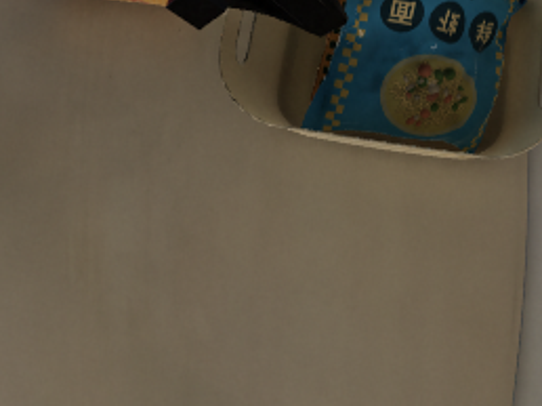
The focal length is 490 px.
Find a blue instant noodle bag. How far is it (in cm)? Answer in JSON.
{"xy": [398, 32], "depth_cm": 35.7}
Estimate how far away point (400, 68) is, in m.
0.36
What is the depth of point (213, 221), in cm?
46.7
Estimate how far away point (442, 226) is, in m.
0.45
